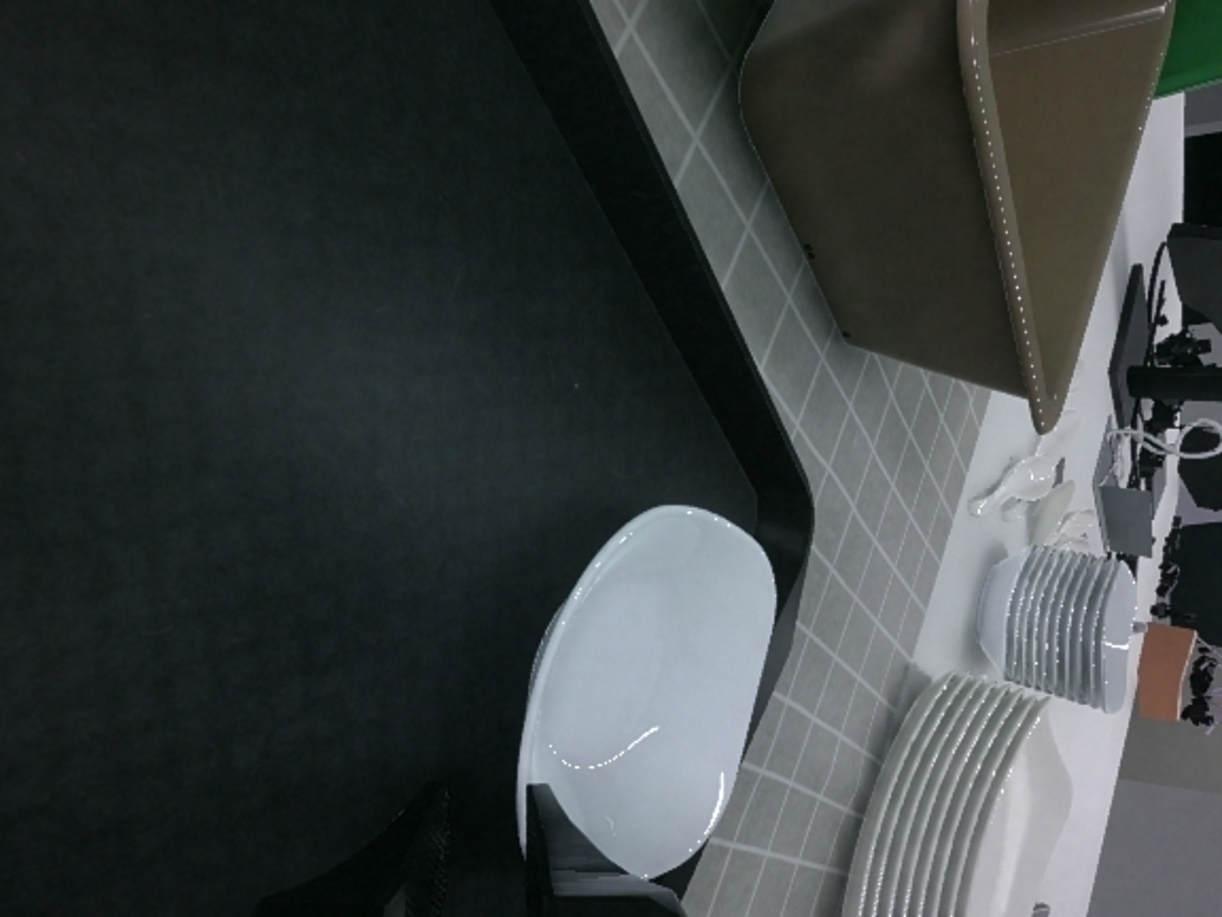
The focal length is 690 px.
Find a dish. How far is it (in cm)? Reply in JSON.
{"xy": [1116, 623], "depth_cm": 61.6}
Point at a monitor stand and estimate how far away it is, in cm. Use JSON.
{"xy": [1131, 330], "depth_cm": 94.2}
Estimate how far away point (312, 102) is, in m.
0.151
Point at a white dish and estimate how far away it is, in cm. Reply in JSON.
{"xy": [633, 680], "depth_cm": 25.4}
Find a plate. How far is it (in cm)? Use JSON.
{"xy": [879, 867], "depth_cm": 42.9}
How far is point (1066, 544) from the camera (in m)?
0.811
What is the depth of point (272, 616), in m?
0.159
